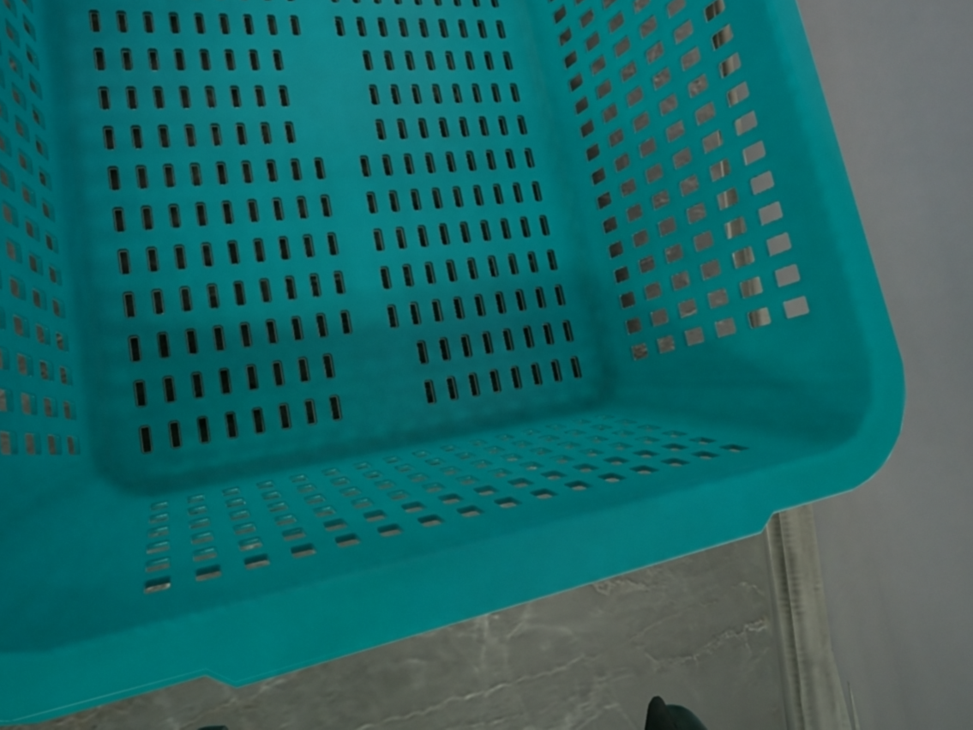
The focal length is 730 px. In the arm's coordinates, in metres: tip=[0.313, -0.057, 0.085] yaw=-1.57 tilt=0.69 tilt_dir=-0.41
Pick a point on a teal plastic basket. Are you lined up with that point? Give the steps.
Teal plastic basket: pixel (39, 587)
Where the gripper would land if lowered straight down: (285, 593)
Gap right in the picture ~ -0.061 m
Gap up in the picture ~ 0.016 m
Picture right, in the arm's axes = (cos(yaw), sin(yaw)) = (cos(-1.57), sin(-1.57)) = (0.001, -1.000)
Picture up, in the arm's axes = (-sin(yaw), cos(yaw)) = (1.000, 0.001)
Move = gap right * picture right + gap up * picture up = -0.061 * (0.001, -1.000) + 0.016 * (1.000, 0.001) = (0.016, 0.061) m
Target = tip + move = (0.313, -0.057) + (0.016, 0.061) = (0.329, 0.004) m
Distance to move = sqrt(0.016**2 + 0.061**2) = 0.063 m
Lined up (within 0.02 m)? 0.063 >= 0.02, so no
